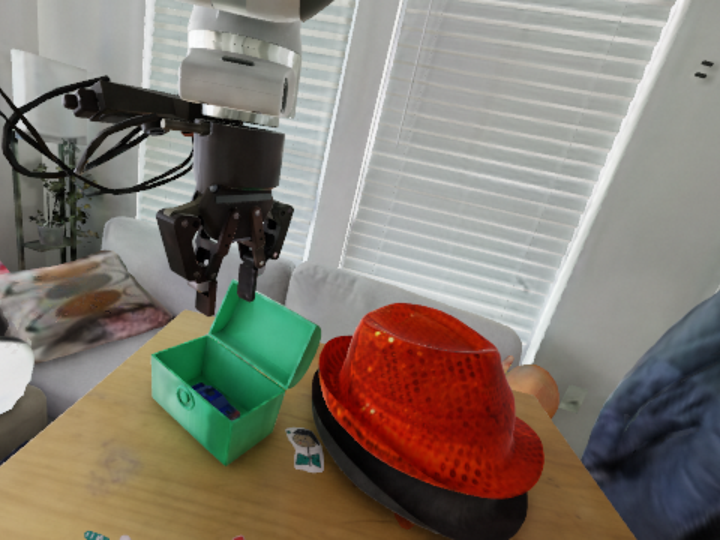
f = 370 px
Camera distance of the red hat seen at (435, 371)? Measure in centimetres. Use a full sentence.
The red hat seen at (435, 371) sits 35.9 centimetres from the camera.
How much distance separates the camera from the green box seen at (272, 335)? Measure in centimetres. Use a full sentence.
Seen from the camera, the green box seen at (272, 335) lies at a depth of 44.2 centimetres.
Depth estimate for the patterned cushion seen at (65, 309), please. Measure in centimetres. Use a full sentence.
Along the camera's viewing axis, the patterned cushion seen at (65, 309) is 113.7 centimetres out.
What is the Euclidean distance between the green box seen at (272, 335) and the patterned cushion seen at (65, 309)? Measure in centimetres. Use a full sentence.
As the crow flies, the green box seen at (272, 335) to the patterned cushion seen at (65, 309) is 112.5 centimetres.
closest to cam between the spot at pixel (449, 524) and the spot at pixel (543, 422)? Use a full sentence.
Comparing the spot at pixel (449, 524) and the spot at pixel (543, 422), the smaller distance from the camera belongs to the spot at pixel (449, 524).
I'm trying to figure out if the spot at pixel (455, 431) or the spot at pixel (15, 194) is closer to the camera. Which? Use a full sentence.
Between the spot at pixel (455, 431) and the spot at pixel (15, 194), the one that comes first in depth is the spot at pixel (455, 431).
